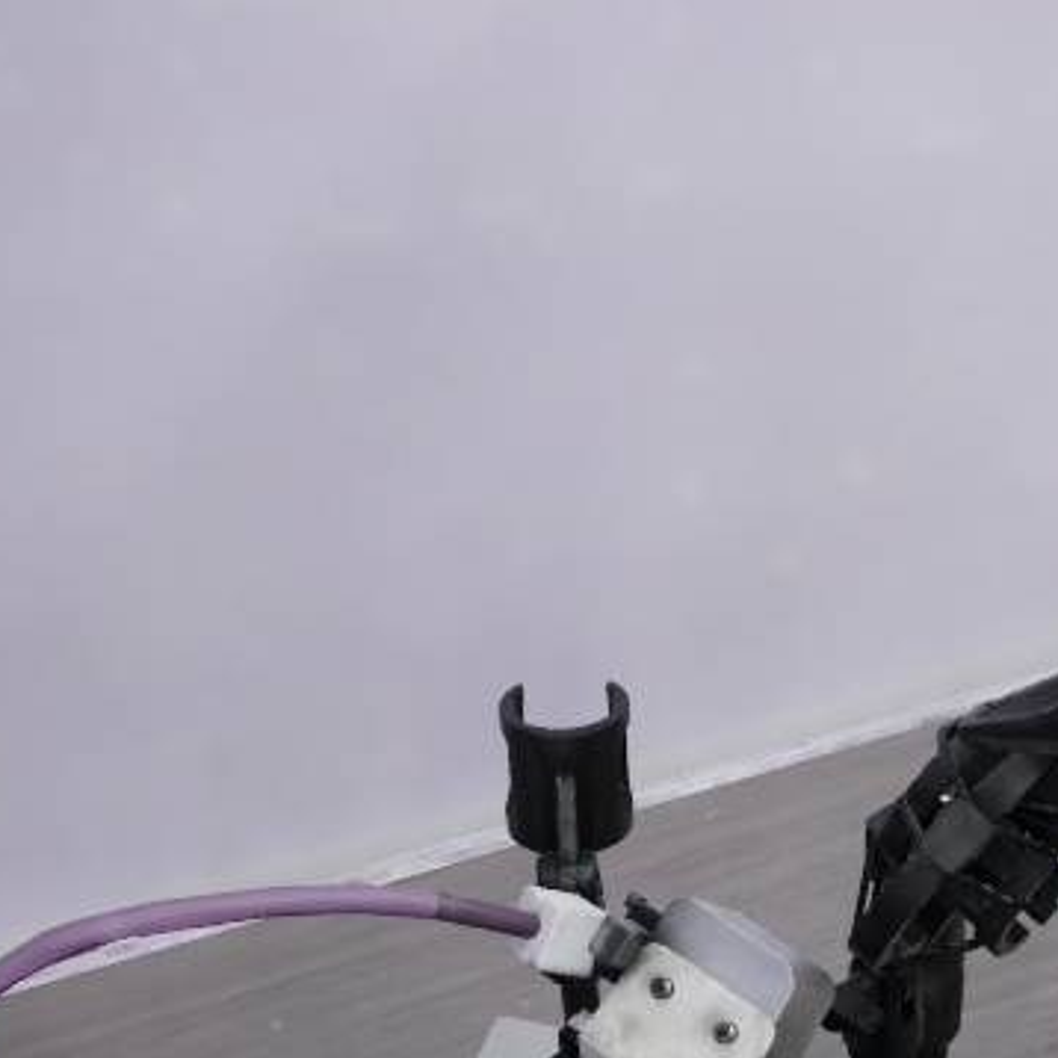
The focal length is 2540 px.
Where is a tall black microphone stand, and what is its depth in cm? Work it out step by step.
Position in the image: (560, 772)
Edge pixels: (505, 800), (632, 794)
Span in pixels = √((632 - 505)² + (800 - 794)²) = 127 px
Actual span ≈ 4.0 cm
Distance = focal length · actual span / span in pixels = 2540 · 4.0 / 127 = 80.0 cm
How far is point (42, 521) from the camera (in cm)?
105.8
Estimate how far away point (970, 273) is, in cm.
122.6
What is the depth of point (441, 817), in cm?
125.5
